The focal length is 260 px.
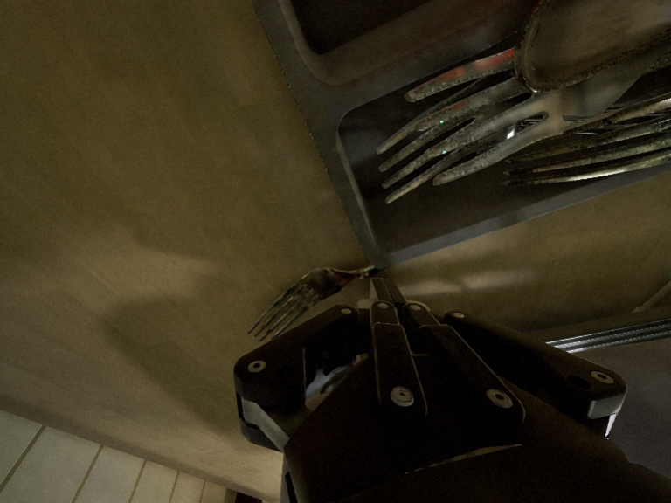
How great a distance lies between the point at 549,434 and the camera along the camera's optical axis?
6.5cm

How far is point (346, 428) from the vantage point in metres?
0.064

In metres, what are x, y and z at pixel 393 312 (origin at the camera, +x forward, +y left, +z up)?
(0.116, -0.026, -0.028)

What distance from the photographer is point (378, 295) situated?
0.140 meters

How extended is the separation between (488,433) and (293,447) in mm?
49

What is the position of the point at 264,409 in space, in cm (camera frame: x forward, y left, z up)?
(7.6, 2.1, -4.7)

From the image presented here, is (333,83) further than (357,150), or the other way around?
(357,150)

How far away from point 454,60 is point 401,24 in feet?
0.104

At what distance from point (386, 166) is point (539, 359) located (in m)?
0.086

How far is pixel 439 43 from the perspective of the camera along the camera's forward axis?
0.194ft

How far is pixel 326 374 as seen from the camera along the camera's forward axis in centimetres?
10.9

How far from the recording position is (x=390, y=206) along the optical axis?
0.117 metres

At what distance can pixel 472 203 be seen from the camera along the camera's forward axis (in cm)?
10.0

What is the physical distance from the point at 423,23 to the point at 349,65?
0.024m

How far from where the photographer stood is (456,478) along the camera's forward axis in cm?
3.4

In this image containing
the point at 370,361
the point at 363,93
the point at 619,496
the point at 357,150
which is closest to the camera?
the point at 619,496

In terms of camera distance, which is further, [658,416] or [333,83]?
[658,416]
